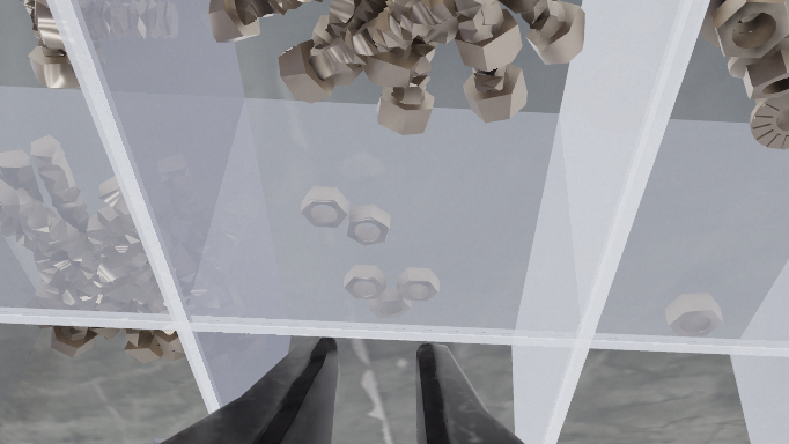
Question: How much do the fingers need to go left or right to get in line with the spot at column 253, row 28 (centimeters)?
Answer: Left 1.3 centimeters

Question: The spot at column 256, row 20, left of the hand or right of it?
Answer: Left

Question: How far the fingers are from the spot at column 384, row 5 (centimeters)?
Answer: 6.3 centimeters

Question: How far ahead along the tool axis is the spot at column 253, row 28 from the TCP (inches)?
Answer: 0.3 inches

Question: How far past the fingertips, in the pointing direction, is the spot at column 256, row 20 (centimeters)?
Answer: 0.7 centimeters

